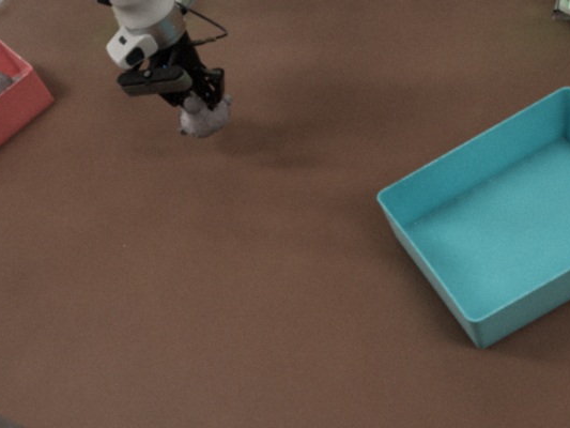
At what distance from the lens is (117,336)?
3.269ft

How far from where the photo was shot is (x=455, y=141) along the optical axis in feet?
3.296

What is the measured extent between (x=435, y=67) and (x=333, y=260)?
434mm

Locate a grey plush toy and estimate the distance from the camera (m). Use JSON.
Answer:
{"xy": [194, 110], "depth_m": 1.050}

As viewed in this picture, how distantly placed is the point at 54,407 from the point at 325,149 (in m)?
0.628

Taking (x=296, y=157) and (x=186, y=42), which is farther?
(x=296, y=157)

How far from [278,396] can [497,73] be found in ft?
2.191

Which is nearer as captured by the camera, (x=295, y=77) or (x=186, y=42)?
(x=186, y=42)

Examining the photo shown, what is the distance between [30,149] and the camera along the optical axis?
1.388m

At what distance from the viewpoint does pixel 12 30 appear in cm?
177.0

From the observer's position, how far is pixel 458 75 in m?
1.089

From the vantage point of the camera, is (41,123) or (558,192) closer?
(558,192)

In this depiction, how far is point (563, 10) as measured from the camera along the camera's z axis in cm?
106.2

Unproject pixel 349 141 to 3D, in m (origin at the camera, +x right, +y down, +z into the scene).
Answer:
(0.115, -0.130, 1.081)

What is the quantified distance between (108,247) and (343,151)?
18.57 inches

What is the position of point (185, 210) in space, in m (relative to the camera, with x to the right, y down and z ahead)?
(-0.185, -0.007, 1.114)

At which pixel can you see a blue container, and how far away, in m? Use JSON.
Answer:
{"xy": [549, 242], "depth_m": 0.844}

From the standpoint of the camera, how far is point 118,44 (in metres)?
0.936

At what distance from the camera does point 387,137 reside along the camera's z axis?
1.057 meters
